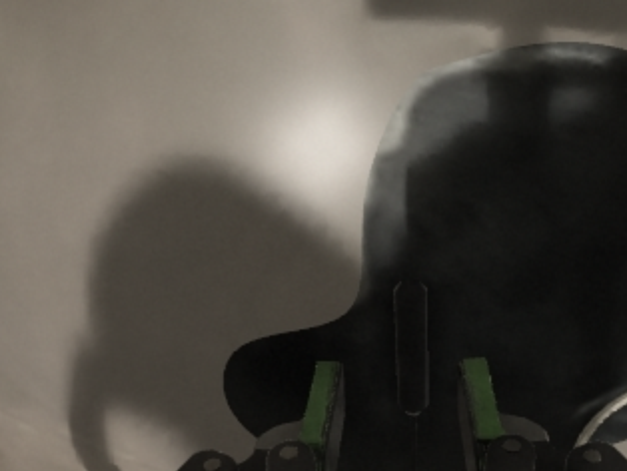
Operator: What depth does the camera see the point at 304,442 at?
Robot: 11.8 centimetres
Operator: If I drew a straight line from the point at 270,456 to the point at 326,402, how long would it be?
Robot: 2.7 centimetres
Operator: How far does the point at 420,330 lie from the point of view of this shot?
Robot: 15.8 centimetres
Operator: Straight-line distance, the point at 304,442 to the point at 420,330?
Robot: 5.9 centimetres
